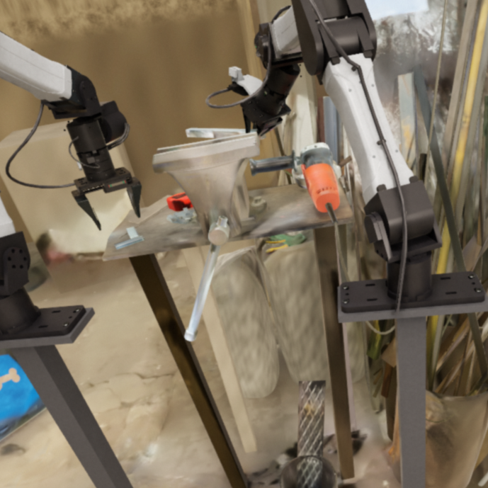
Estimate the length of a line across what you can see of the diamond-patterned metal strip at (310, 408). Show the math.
Actual size ≈ 21.9 cm
Edges: (309, 455), (312, 380)
Apparent size = sqrt((312 - 309)^2 + (455 - 380)^2) = 75 px
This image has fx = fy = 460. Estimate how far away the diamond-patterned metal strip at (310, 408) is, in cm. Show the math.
Depth = focal length * actual size / apparent size = 460 * 21.9 / 75 = 134.3 cm
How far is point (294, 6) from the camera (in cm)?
64.3
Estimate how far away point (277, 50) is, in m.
0.821
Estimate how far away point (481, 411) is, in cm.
117.5
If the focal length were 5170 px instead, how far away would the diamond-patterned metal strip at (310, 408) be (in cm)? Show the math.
Depth = focal length * actual size / apparent size = 5170 * 21.9 / 75 = 1509.6 cm
